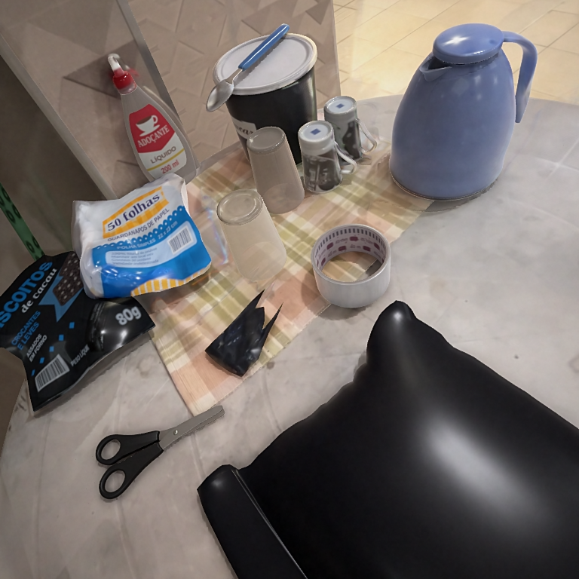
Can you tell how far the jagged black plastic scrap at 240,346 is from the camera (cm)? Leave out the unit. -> 43.2
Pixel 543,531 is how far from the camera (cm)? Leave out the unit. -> 24.8
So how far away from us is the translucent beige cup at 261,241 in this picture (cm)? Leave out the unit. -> 44.3
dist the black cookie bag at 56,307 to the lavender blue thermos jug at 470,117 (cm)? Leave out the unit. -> 53.4
